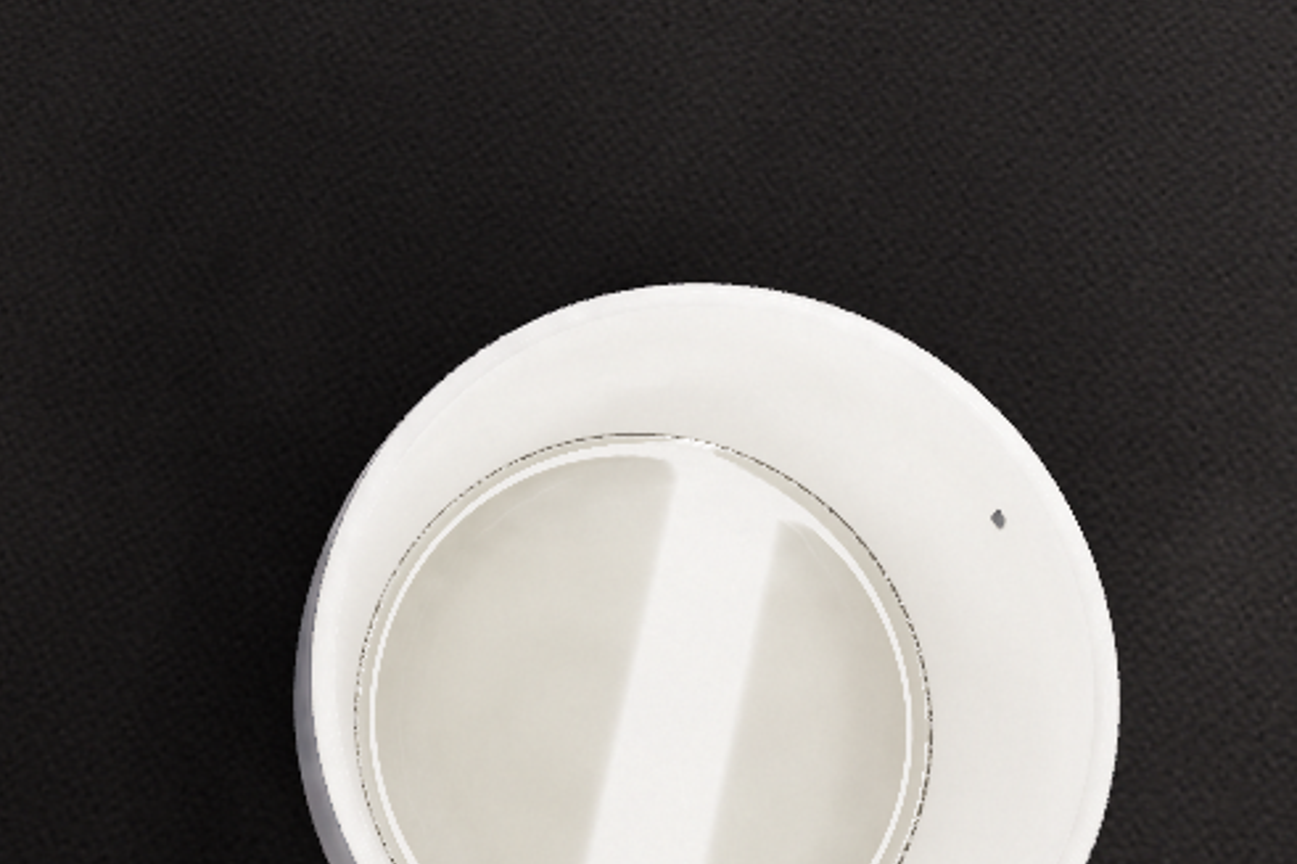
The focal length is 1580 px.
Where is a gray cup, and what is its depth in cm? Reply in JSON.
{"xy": [833, 685], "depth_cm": 22.6}
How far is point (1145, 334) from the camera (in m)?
0.25
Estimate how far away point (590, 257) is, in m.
0.26
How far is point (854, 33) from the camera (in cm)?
26.3
